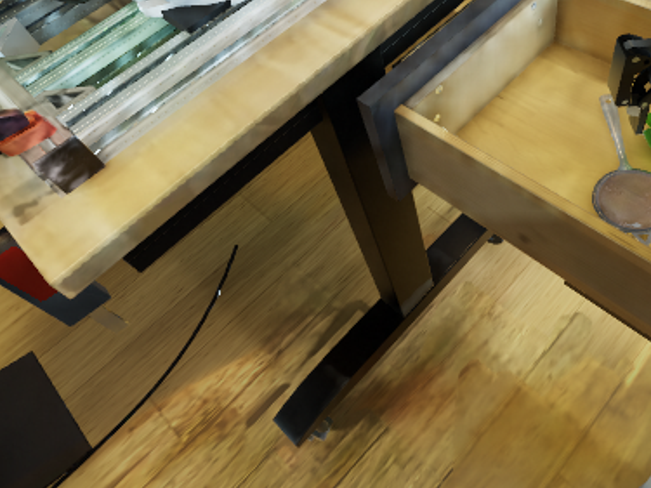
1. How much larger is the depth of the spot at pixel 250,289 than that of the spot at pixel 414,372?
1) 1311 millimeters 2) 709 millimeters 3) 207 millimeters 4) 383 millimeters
3
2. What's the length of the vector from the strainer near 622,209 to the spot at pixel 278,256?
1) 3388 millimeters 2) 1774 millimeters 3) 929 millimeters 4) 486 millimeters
3
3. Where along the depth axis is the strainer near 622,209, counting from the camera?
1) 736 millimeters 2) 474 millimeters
2
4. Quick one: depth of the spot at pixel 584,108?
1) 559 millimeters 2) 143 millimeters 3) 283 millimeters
1
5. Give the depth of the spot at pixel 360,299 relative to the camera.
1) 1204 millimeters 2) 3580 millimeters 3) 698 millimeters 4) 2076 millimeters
1
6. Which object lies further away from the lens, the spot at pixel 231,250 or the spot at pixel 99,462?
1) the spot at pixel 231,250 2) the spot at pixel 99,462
1
